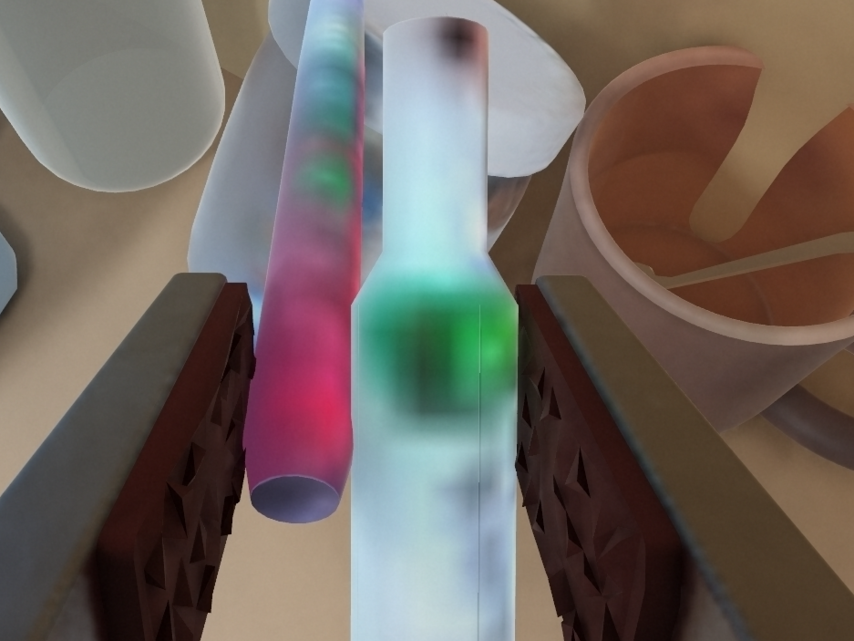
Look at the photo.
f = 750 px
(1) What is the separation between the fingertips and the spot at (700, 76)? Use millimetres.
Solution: 178 millimeters
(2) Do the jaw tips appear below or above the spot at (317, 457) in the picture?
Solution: above
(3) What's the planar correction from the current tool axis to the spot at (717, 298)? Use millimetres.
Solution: right 121 millimeters, down 64 millimeters
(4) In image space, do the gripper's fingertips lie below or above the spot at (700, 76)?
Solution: below
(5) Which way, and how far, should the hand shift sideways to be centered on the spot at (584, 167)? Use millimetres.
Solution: right 53 millimeters
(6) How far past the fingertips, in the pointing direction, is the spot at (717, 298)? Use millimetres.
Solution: 175 millimeters
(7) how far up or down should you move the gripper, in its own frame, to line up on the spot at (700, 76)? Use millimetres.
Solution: up 13 millimeters
